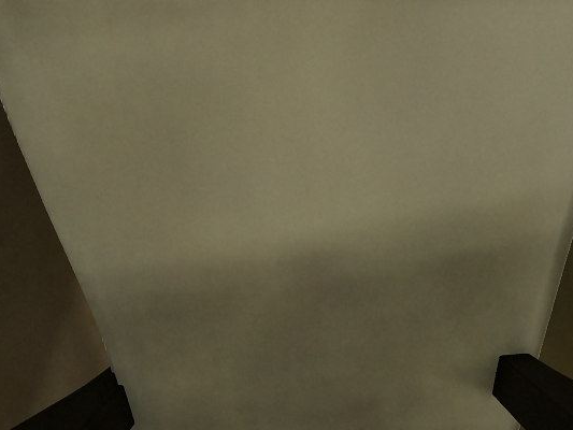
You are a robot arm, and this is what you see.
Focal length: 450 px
Question: What is the depth value of the surface at (x=82, y=48)? Give it in millimeters.
Answer: Roughly 51 mm from the viewpoint.

Question: Say which is more distant from the camera: the surface at (x=262, y=370) or the surface at (x=104, y=356).
Answer: It would be the surface at (x=104, y=356).

Question: The surface at (x=211, y=302) is how far from the camera? Give it in millimeters.
Answer: Looks like 73 mm.

Question: In the actual world, the surface at (x=313, y=149) is how far from the surface at (x=82, y=48)? Give it in millimeters.
Answer: Straight line: 30 mm.

Question: I need to know if the surface at (x=313, y=149) is closer than 140 mm to the camera.
Answer: yes

Question: Seen from the camera, which is farther off, the surface at (x=369, y=51) or the surface at (x=464, y=395)?
Answer: That would be the surface at (x=464, y=395).

Question: In the actual world, the surface at (x=104, y=356) is how far from the surface at (x=262, y=370)? Give it in millimeters.
Answer: It's about 140 mm.

